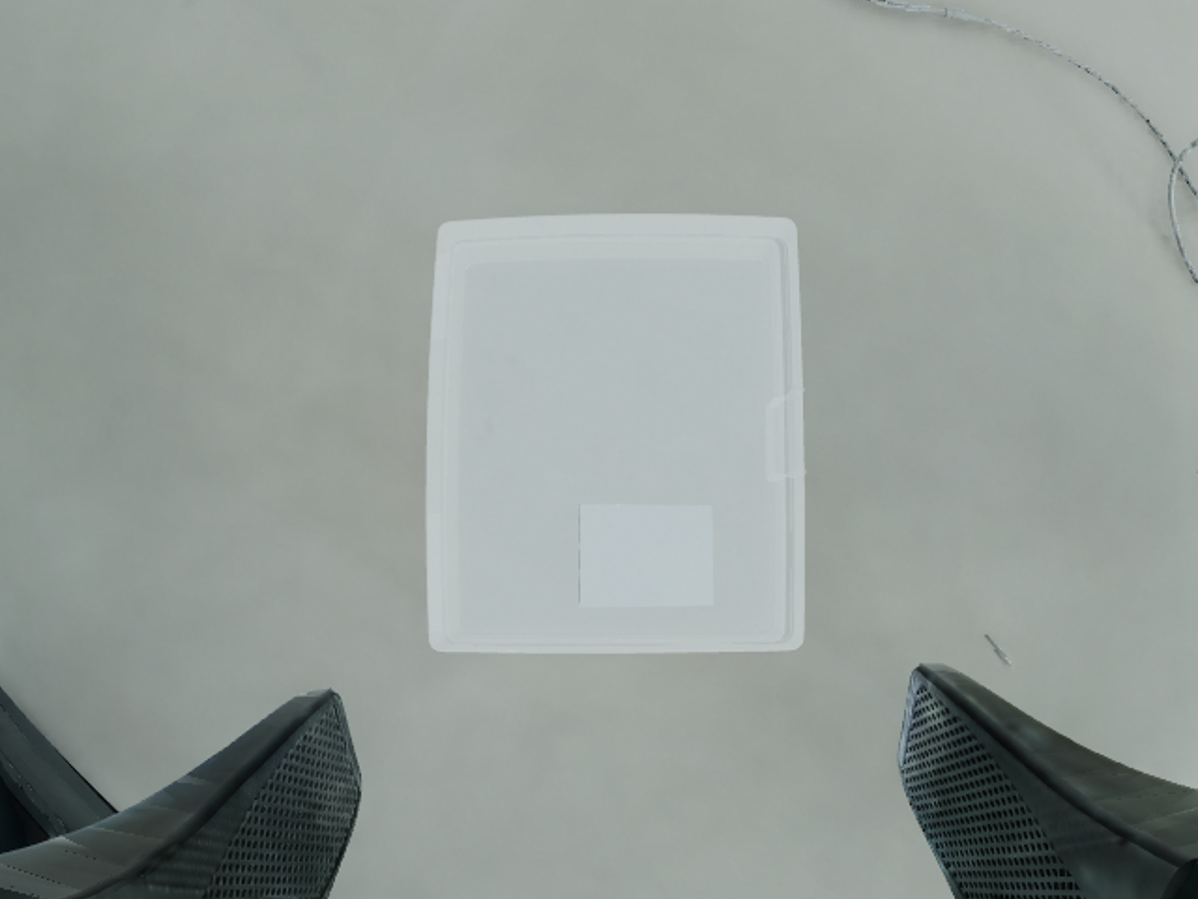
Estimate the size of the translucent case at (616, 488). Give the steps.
True size ~ 10.6 cm
Endpoints: (616, 213), (616, 653)
Size in the image = 653 - 213 = 440 px
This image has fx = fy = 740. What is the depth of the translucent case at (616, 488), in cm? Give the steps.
Distance from the camera = focal length * true size / size in the image = 740 * 10.6 / 440 = 17.8 cm
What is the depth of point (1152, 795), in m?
0.07
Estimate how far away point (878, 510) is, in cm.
20.3
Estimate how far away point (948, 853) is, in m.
0.10
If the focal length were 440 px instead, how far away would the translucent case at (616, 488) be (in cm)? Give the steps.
Distance from the camera = focal length * true size / size in the image = 440 * 10.6 / 440 = 10.6 cm
